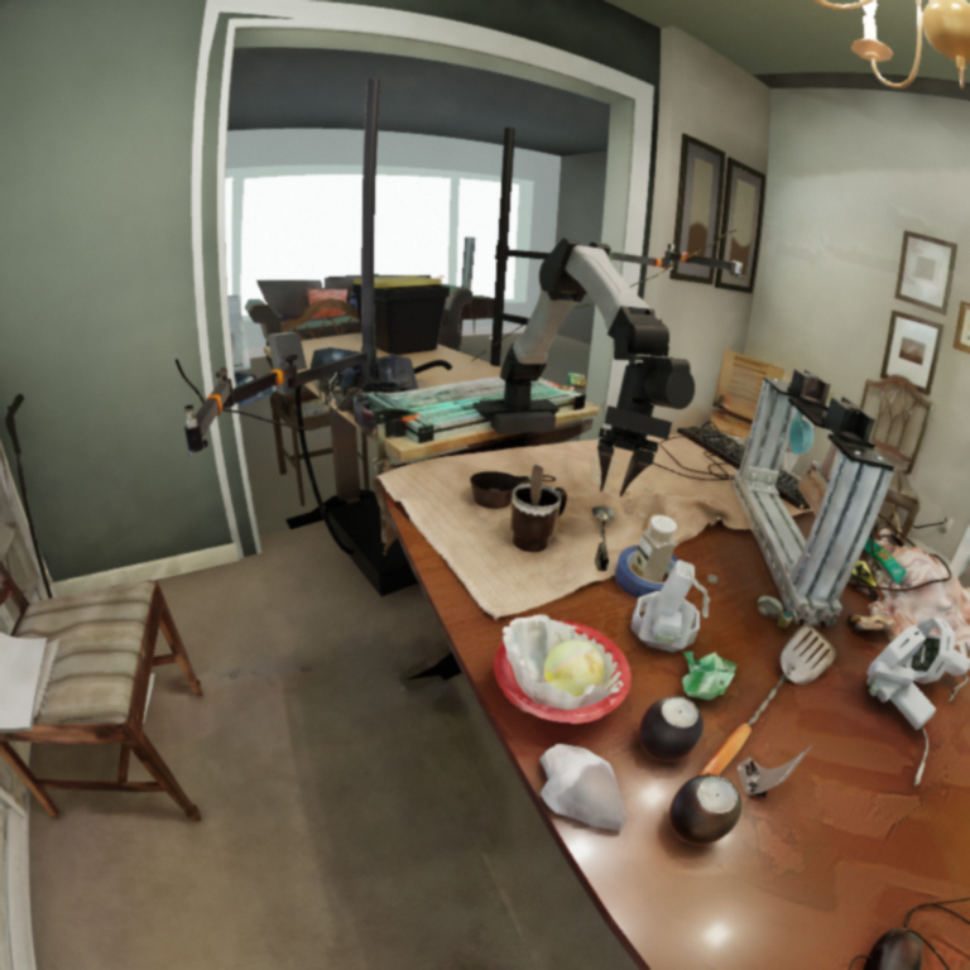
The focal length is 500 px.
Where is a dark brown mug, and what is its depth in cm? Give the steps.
Position in the image: (542, 526)
Endpoints: (510, 516), (556, 520)
Apparent size = √((556 − 510)² + (520 − 516)²) = 46 px
Real size ≈ 7.1 cm
Distance from the camera = focal length × real size ÷ apparent size = 500 × 7.1 ÷ 46 = 77.2 cm
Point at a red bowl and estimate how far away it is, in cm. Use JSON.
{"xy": [522, 702], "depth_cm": 46.4}
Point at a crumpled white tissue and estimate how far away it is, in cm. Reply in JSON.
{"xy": [582, 772], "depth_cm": 39.8}
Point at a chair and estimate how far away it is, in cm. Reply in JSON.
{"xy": [77, 683], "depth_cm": 74.3}
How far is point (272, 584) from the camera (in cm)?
181.0
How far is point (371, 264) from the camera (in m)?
1.115
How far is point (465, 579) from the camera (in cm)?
70.3
